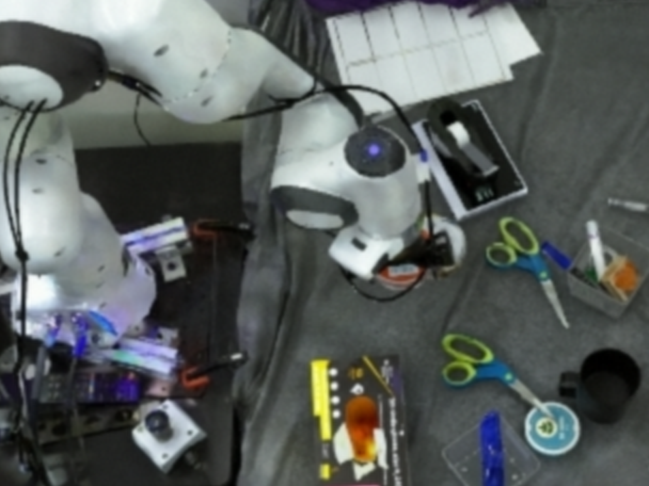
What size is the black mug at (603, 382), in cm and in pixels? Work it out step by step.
Physical size ≈ 11.0 cm
Edge pixels: (579, 411), (629, 353)
Size in pixels = √((629 − 579)² + (411 − 353)²) = 77 px
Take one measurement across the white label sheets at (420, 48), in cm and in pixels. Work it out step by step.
Physical size ≈ 27.8 cm
Edge pixels: (339, 68), (497, 31)
Size in pixels = √((497 − 339)² + (68 − 31)²) = 162 px
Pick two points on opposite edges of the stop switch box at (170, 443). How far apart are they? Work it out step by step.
Physical size ≈ 8.1 cm
Edge pixels: (153, 460), (194, 420)
Size in pixels = √((194 − 153)² + (460 − 420)²) = 57 px
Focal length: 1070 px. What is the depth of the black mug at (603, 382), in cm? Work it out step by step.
Depth = focal length × physical size ÷ size in pixels = 1070 × 11.0 ÷ 77 = 152.9 cm
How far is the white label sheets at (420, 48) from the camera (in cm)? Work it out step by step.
Depth = focal length × physical size ÷ size in pixels = 1070 × 27.8 ÷ 162 = 183.6 cm
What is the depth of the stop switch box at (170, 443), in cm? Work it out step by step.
Depth = focal length × physical size ÷ size in pixels = 1070 × 8.1 ÷ 57 = 152.1 cm
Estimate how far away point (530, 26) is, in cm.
185.0
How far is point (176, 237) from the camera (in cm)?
168.4
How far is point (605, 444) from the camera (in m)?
1.54
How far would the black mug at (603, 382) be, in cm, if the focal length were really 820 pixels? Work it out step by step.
Depth = focal length × physical size ÷ size in pixels = 820 × 11.0 ÷ 77 = 117.1 cm
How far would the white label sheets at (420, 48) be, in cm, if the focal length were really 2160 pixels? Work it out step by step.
Depth = focal length × physical size ÷ size in pixels = 2160 × 27.8 ÷ 162 = 370.7 cm
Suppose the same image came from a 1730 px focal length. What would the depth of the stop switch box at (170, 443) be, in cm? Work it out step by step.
Depth = focal length × physical size ÷ size in pixels = 1730 × 8.1 ÷ 57 = 245.8 cm
